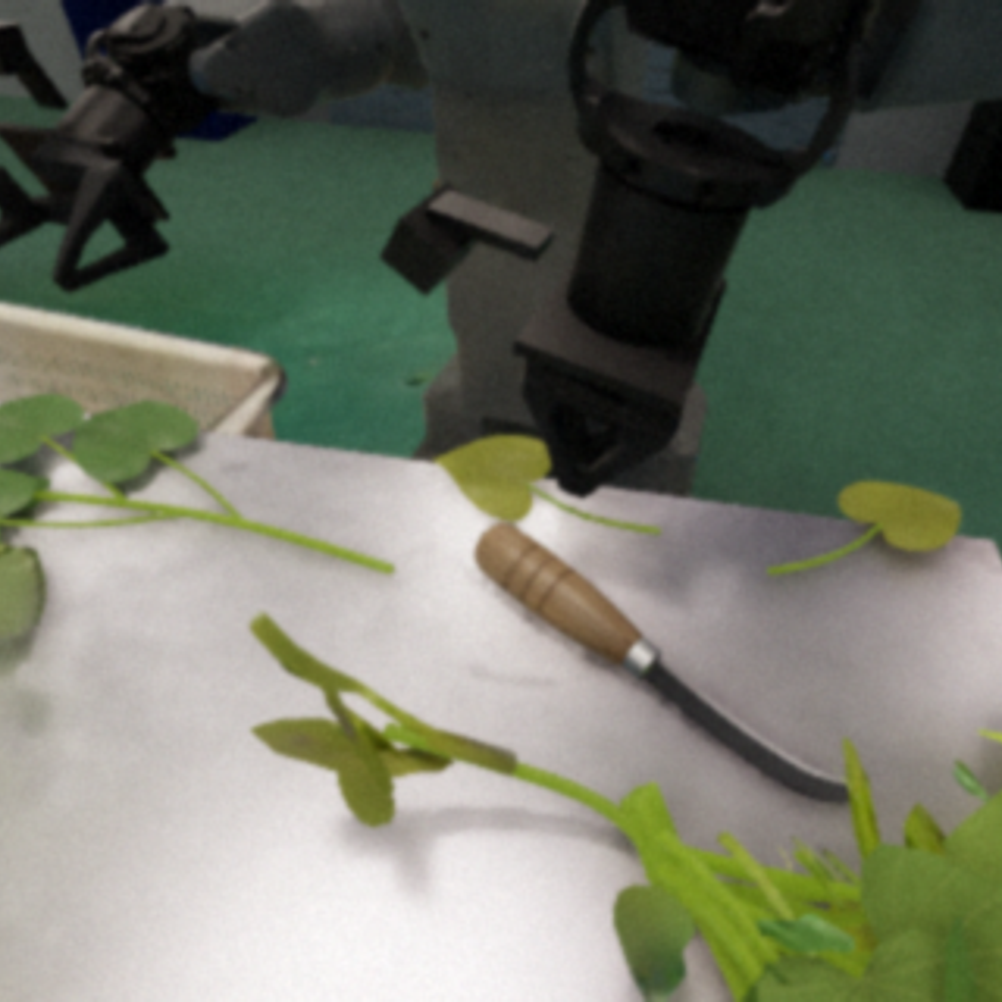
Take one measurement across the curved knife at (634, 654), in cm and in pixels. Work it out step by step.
Physical size ≈ 17.1 cm
Endpoints: (482, 535), (820, 801)
Size in pixels = √((820 - 482)² + (801 - 535)²) = 430 px
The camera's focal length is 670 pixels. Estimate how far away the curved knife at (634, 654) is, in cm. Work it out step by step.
Distance from the camera = focal length · physical size / size in pixels = 670 · 17.1 / 430 = 26.6 cm
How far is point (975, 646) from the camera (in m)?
0.30
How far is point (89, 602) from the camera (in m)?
0.31
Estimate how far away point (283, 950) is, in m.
0.21
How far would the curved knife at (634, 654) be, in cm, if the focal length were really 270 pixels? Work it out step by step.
Distance from the camera = focal length · physical size / size in pixels = 270 · 17.1 / 430 = 10.7 cm
